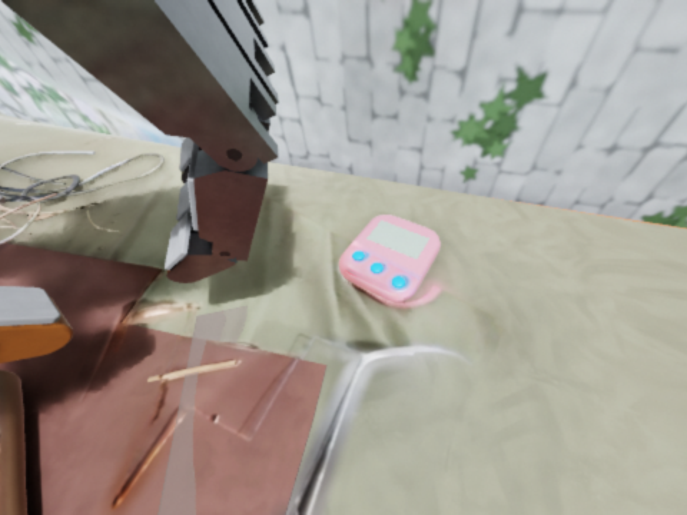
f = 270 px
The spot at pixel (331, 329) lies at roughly one hundred eighty-nine millimetres from the camera.
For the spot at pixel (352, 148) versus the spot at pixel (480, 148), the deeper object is the spot at pixel (352, 148).
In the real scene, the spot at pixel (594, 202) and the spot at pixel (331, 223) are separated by two hundred seventy-three millimetres, point to point.
